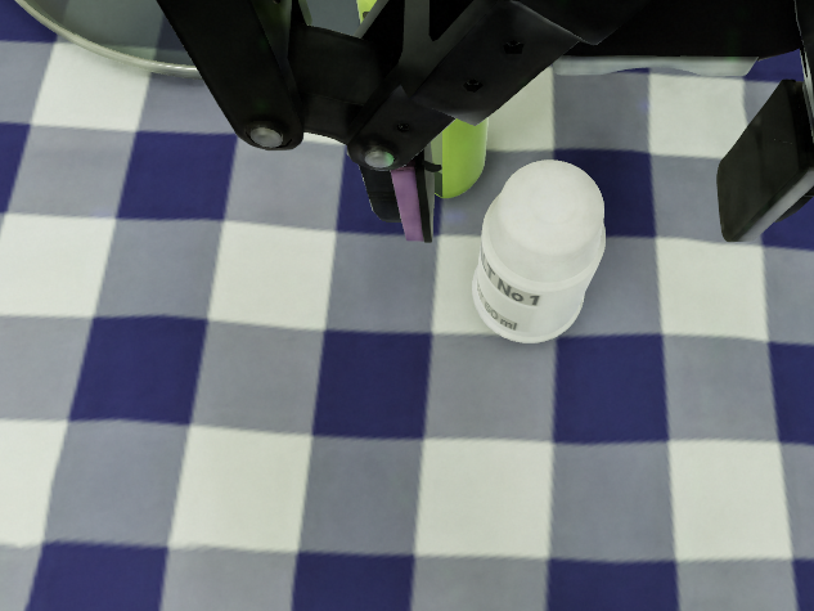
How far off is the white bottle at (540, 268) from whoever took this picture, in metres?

0.181 m.

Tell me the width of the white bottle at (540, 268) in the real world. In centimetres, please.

3.8 cm.

